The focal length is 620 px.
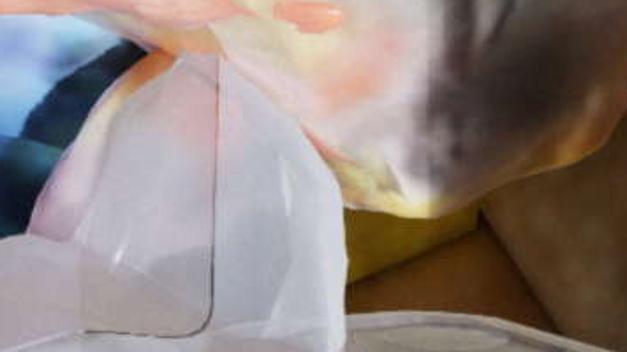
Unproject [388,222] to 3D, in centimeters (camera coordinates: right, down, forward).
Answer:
(3.4, 2.1, 27.9)

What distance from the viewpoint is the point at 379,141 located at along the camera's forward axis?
0.442 ft

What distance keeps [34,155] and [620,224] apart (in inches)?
7.49

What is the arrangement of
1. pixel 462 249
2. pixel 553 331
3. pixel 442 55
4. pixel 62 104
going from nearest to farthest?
pixel 442 55 → pixel 62 104 → pixel 553 331 → pixel 462 249

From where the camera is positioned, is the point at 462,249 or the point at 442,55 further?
the point at 462,249

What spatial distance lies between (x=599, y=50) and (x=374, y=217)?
15.5 cm

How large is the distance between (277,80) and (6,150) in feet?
0.368

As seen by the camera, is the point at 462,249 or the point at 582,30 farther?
the point at 462,249

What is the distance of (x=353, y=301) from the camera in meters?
0.304

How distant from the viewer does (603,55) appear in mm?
128

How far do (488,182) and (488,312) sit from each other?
15.2 centimetres

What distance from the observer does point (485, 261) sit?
304 mm

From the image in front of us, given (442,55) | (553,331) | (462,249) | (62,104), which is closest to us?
(442,55)

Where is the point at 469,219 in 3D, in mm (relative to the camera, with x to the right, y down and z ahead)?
(79, 22, 305)

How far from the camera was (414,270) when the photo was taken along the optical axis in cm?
30.8

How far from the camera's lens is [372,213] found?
26.8 centimetres

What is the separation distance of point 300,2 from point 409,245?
0.706 ft

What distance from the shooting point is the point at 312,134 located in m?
0.138

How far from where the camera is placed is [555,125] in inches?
5.58

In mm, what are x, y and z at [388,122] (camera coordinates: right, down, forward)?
(16, -11, 129)

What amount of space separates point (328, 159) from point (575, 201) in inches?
4.76

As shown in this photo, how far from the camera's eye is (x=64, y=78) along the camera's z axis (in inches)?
7.22

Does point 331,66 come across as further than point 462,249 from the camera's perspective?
No
